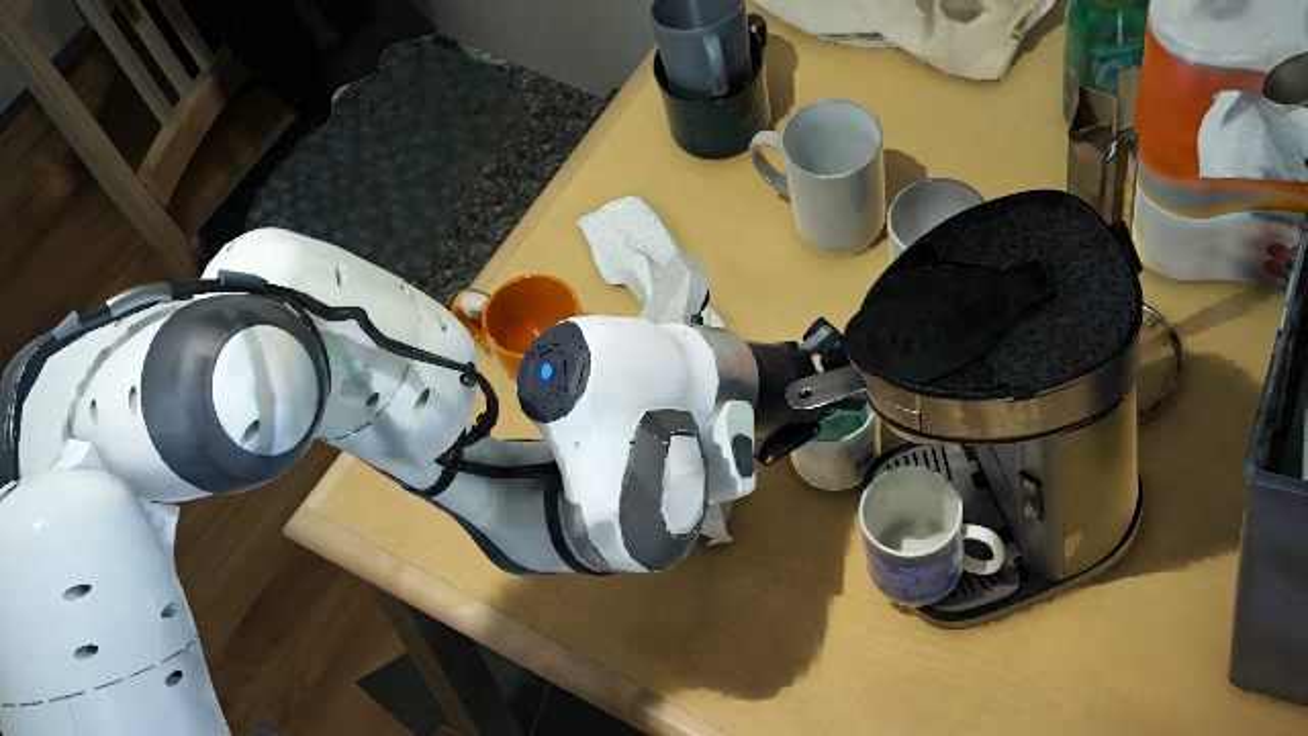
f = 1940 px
I need the width of the cup near column 926, row 520.
0.09 meters.

Distance from camera: which is greater, the coffee maker near column 998, row 364 or the cup near column 926, row 520?
The cup.

how far between the coffee maker near column 998, row 364 and the cup near column 926, row 520
0.29 meters.

